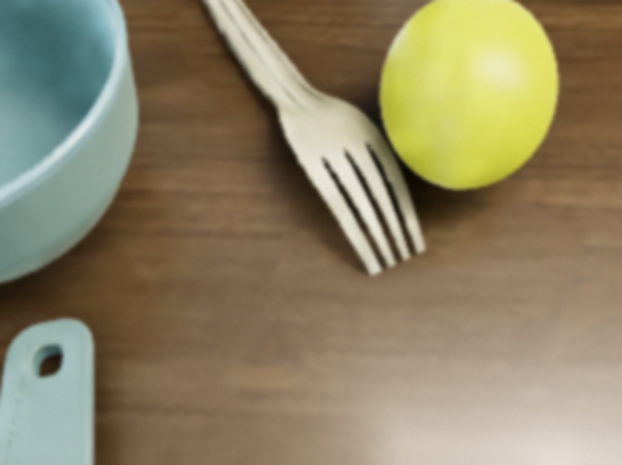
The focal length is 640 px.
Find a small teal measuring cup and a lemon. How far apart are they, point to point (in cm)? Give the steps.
Small teal measuring cup: at (21, 419), depth ≈ 14.2 cm
Lemon: at (501, 93), depth ≈ 15.5 cm
Difference in the image plane ≈ 13.3 cm
Depth difference = 15.5 − 14.2 = 1.3 cm
Distance = √(difference in the image plane² + depth difference²) = √(13.3² + 1.3²) = 13.4 cm
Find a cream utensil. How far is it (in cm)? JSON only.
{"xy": [319, 135], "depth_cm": 18.1}
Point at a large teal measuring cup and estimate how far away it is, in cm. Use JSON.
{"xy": [21, 57], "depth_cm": 19.8}
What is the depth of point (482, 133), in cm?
15.6
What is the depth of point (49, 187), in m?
0.132
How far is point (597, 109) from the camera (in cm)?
20.1
